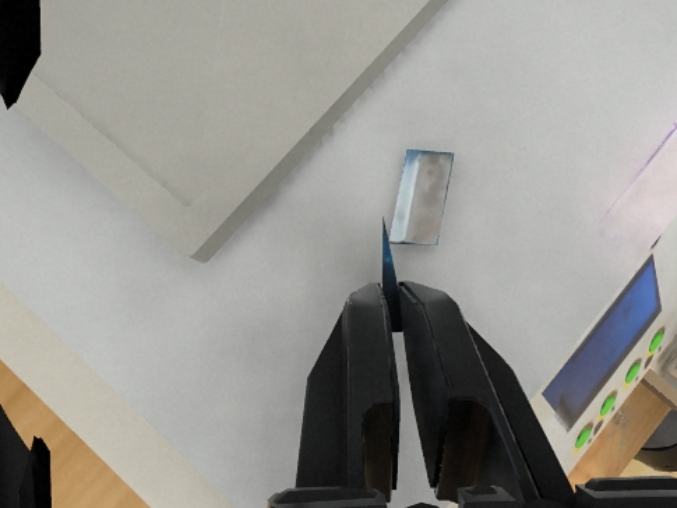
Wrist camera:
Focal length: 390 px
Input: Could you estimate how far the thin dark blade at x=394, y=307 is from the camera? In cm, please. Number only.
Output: 10.6
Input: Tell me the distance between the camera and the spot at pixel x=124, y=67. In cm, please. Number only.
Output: 14.6
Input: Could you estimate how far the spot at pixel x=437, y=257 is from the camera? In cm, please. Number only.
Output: 14.7
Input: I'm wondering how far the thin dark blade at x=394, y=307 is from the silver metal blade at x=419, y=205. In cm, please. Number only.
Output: 5.6
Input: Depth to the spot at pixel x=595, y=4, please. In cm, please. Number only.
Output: 16.7
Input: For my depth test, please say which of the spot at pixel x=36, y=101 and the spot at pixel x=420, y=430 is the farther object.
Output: spot at pixel x=36, y=101
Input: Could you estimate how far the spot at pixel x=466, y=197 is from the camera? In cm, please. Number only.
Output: 15.1
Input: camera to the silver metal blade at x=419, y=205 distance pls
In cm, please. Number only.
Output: 14.9
